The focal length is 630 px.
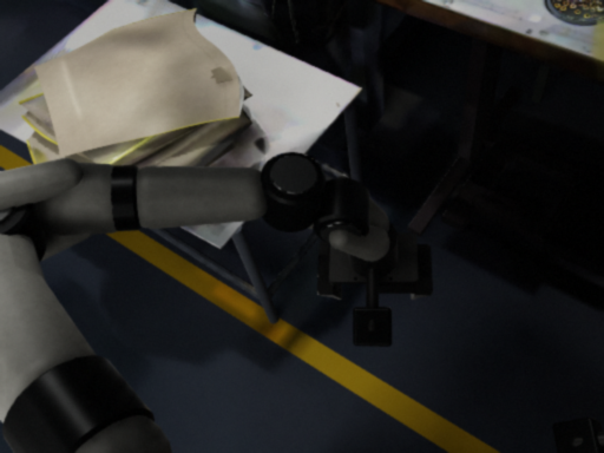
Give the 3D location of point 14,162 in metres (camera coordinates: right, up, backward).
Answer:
(-0.932, 0.209, -2.039)

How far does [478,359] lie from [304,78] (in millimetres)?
779

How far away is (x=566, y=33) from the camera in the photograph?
1.025 m

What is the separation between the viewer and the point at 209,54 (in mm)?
1223

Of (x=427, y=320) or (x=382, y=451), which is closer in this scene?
(x=382, y=451)

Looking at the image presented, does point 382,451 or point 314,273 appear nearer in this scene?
point 382,451

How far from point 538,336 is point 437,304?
0.250 m

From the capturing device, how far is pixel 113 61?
1257 millimetres

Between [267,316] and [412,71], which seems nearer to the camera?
[267,316]

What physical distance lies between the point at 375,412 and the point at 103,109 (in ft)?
2.964

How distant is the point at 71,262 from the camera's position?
1.807 meters

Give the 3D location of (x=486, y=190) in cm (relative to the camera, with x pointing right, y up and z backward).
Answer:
(50.2, 9.8, -170.9)

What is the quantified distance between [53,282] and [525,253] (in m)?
1.296

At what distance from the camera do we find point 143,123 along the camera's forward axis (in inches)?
47.03

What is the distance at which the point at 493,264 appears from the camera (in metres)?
1.630

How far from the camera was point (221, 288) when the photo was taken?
1.698 meters

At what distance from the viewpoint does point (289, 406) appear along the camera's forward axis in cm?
150.8
